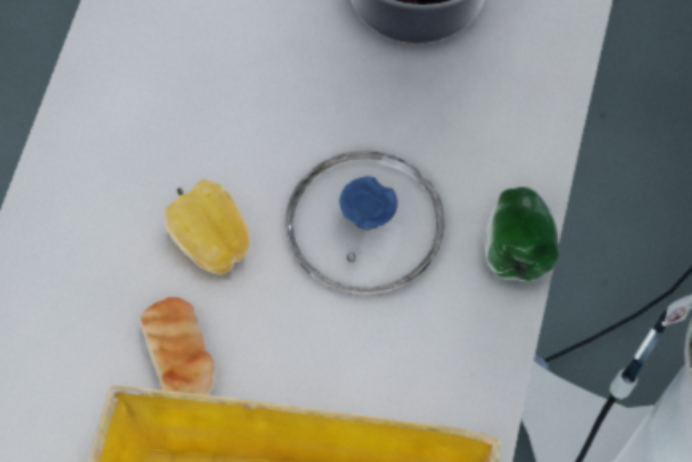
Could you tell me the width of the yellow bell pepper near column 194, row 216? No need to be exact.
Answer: 9 centimetres.
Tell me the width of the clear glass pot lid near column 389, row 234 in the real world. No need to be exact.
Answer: 17 centimetres.
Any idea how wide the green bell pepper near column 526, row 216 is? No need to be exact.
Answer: 7 centimetres.
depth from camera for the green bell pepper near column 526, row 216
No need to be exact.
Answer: 127 centimetres.
